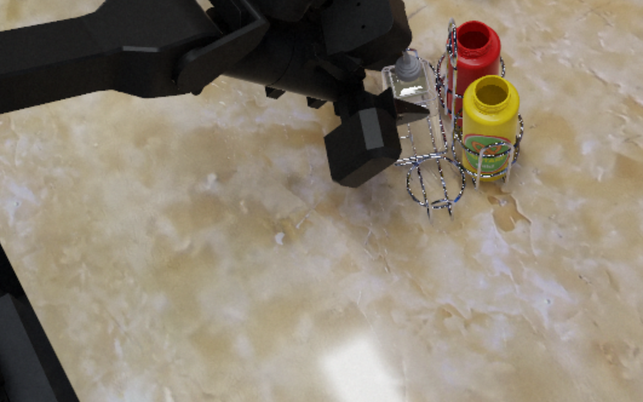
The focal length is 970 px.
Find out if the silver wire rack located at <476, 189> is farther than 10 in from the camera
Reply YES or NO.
YES
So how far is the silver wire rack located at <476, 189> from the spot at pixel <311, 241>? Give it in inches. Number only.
6.2
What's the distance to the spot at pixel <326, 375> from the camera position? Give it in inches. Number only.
33.3
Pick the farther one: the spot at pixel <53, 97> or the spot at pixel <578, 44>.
spot at pixel <578, 44>
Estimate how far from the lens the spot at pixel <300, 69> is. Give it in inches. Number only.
28.3
